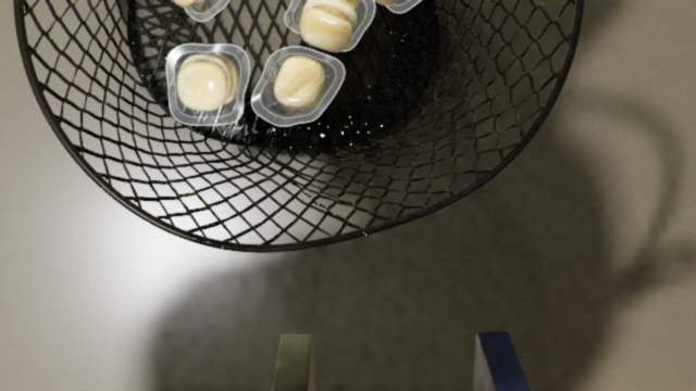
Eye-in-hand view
Query: Could you tell me how far apart the black wire mesh basket located at 50,117 and pixel 612,297 really are (mm)?
Result: 309 mm.
Query: Pixel 619,276 and pixel 569,288: distance (mm)?
Result: 30 mm.
Query: Range to the black wire mesh basket located at 50,117 (mm)?
Result: 227 mm.
